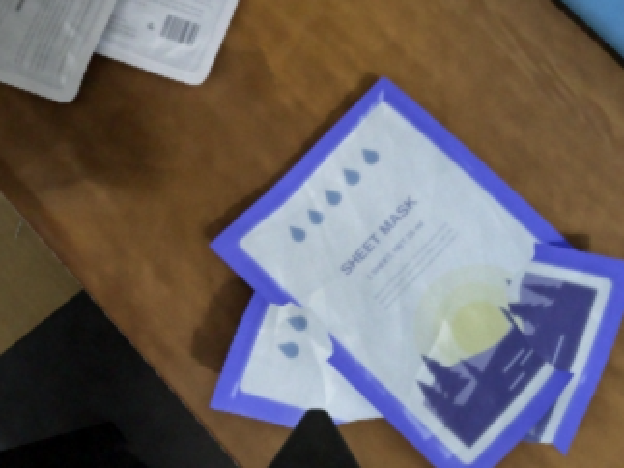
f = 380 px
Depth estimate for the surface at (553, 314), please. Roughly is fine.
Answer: About 17 cm from the camera.
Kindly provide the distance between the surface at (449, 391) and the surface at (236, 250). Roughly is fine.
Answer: Straight line: 12 cm.
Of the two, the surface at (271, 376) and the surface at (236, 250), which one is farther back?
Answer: The surface at (236, 250).
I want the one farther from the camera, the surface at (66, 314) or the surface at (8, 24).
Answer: The surface at (66, 314) is the farther one.
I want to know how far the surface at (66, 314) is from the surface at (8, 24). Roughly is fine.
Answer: About 62 cm, straight-line.
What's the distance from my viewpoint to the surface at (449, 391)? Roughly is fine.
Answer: I'd estimate 16 cm.
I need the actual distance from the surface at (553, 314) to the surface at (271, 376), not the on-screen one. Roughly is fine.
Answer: Close to 14 cm.
